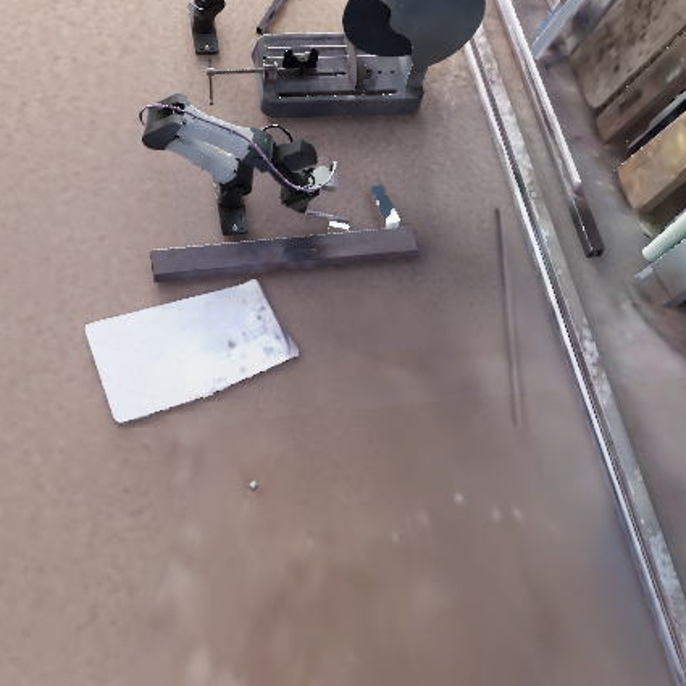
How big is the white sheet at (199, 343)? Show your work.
True size ≈ 44.9 cm
Edges: (100, 375), (276, 319)
Size in pixels = √((276 - 100)² + (375 - 319)²) = 185 px
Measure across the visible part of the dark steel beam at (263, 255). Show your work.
True size ≈ 67.2 cm
Edges: (151, 266), (414, 242)
Size in pixels = √((414 - 151)² + (266 - 242)²) = 264 px
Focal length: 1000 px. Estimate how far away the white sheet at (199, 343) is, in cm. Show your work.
Distance from the camera = focal length × true size / size in pixels = 1000 × 44.9 / 185 = 242.7 cm
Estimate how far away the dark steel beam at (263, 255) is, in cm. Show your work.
Distance from the camera = focal length × true size / size in pixels = 1000 × 67.2 / 264 = 254.5 cm
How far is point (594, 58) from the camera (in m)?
2.84
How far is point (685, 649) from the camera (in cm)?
207.9
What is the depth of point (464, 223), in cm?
263.2
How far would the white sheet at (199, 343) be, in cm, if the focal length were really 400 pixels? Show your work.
Distance from the camera = focal length × true size / size in pixels = 400 × 44.9 / 185 = 97.1 cm
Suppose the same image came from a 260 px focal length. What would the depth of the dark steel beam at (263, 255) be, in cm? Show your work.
Distance from the camera = focal length × true size / size in pixels = 260 × 67.2 / 264 = 66.2 cm
